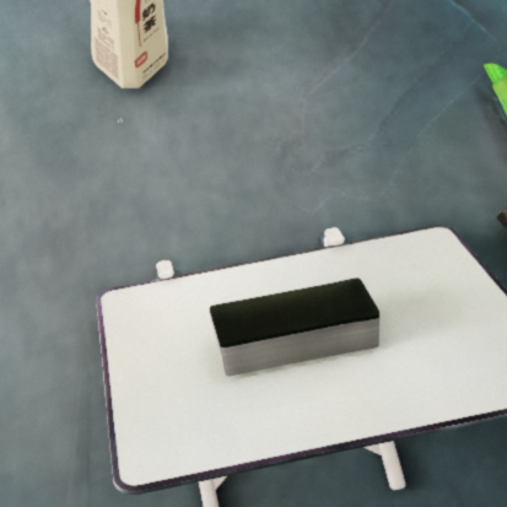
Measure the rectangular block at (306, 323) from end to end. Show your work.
Real span ≈ 11.2 cm
Opposite edges: (216, 341), (379, 310)
Apparent span = sqrt((379 - 216)^2 + (341 - 310)^2) = 166 px
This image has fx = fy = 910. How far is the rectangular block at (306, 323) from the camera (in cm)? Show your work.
Depth = focal length * real span / apparent span = 910 * 11.2 / 166 = 61.4 cm
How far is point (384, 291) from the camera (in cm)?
68.5
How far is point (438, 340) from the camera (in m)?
0.624
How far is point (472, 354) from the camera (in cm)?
60.6
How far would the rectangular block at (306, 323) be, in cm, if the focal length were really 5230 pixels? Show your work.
Depth = focal length * real span / apparent span = 5230 * 11.2 / 166 = 352.9 cm
